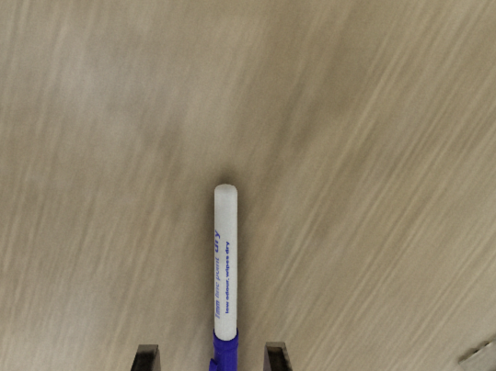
For the fingertips to be even with the marker at <227, 331>, the arm must advance 3 centimetres.
Along its own axes, the gripper should go toward point <269, 104> by 2 centimetres right and 9 centimetres up.
The fingertips would draw level with point <269, 104> after a forward move of 4 centimetres.
In this image, point <261, 278> sits on the gripper's right.
Along the gripper's pointing direction, point <261, 278> lies ahead of the fingertips by 4 centimetres.
